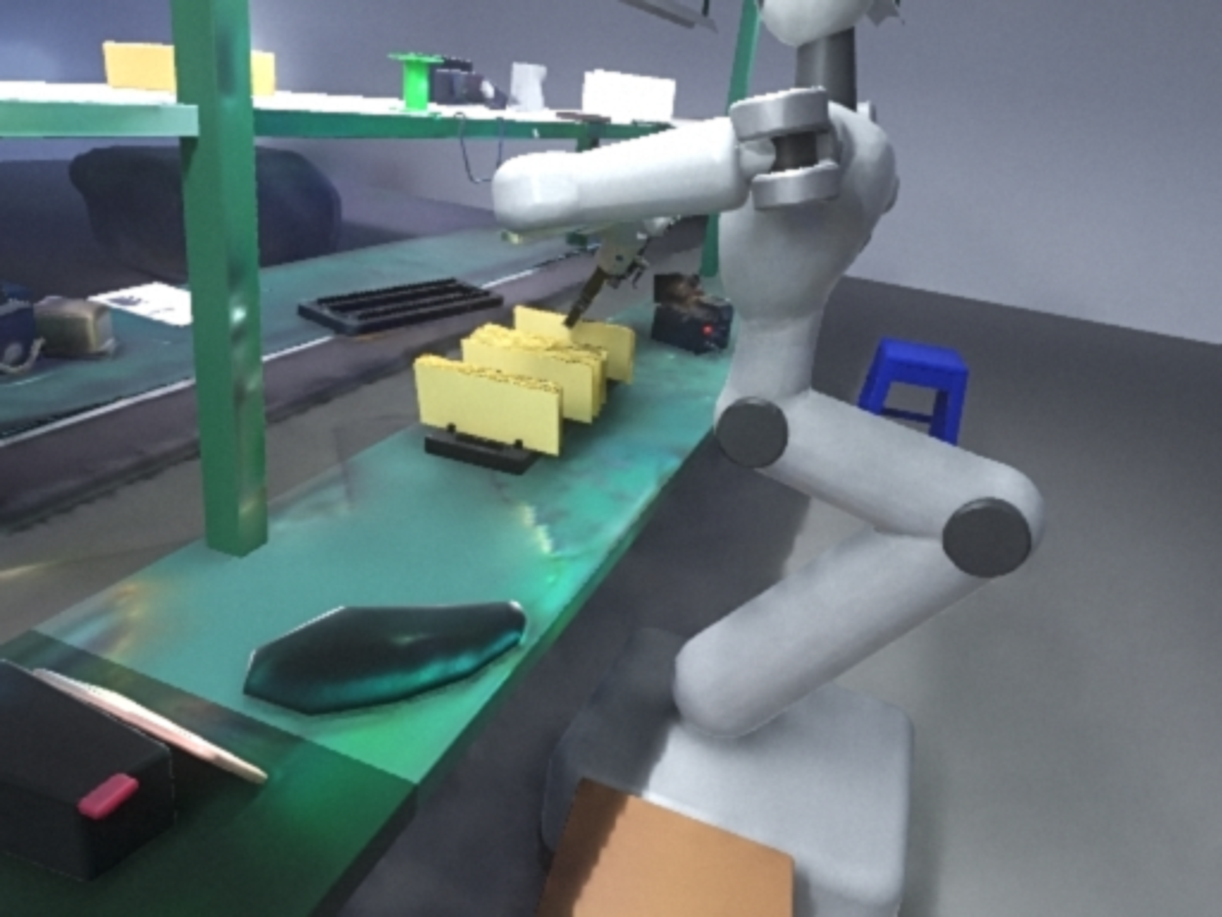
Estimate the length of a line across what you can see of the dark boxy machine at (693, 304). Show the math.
Actual size ≈ 18.1 cm
Edge pixels: (691, 350), (695, 272)
Size in pixels = sqrt((695 - 691)^2 + (350 - 272)^2) = 78 px
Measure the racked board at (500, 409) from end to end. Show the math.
Actual size ≈ 21.6 cm
Edge pixels: (417, 390), (558, 423)
Size in pixels = sqrt((558 - 417)^2 + (423 - 390)^2) = 145 px
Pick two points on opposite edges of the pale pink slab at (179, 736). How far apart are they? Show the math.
Actual size ≈ 18.7 cm
Edge pixels: (41, 668), (266, 780)
Size in pixels = sqrt((266 - 41)^2 + (780 - 668)^2) = 251 px
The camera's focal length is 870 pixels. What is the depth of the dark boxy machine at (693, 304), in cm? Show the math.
Depth = focal length * actual size / size in pixels = 870 * 18.1 / 78 = 201.9 cm
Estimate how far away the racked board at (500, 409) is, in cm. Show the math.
Depth = focal length * actual size / size in pixels = 870 * 21.6 / 145 = 129.6 cm
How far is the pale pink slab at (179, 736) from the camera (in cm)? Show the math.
Depth = focal length * actual size / size in pixels = 870 * 18.7 / 251 = 64.8 cm
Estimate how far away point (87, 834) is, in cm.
54.9
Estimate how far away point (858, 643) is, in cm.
128.4
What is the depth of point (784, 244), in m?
1.085
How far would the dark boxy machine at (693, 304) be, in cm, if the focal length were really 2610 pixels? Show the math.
Depth = focal length * actual size / size in pixels = 2610 * 18.1 / 78 = 605.7 cm
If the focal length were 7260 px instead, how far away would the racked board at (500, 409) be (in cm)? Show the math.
Depth = focal length * actual size / size in pixels = 7260 * 21.6 / 145 = 1081.5 cm
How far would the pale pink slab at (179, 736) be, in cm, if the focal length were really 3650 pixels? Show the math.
Depth = focal length * actual size / size in pixels = 3650 * 18.7 / 251 = 271.9 cm
